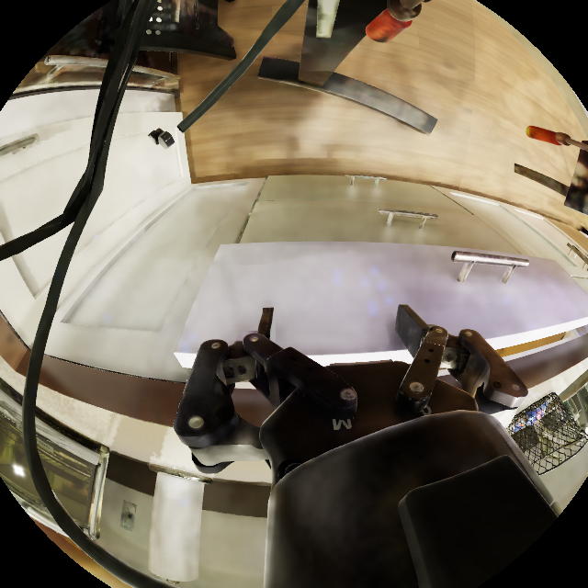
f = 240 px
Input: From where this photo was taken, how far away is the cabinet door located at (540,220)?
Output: Close to 69.0 cm.
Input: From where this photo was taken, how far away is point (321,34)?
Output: Close to 13.7 cm.
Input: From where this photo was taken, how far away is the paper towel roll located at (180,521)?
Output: Close to 32.4 cm.
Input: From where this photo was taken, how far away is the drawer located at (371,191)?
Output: Close to 59.4 cm.
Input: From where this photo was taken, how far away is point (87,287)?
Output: Close to 28.6 cm.
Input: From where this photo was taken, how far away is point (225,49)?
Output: Close to 47.4 cm.
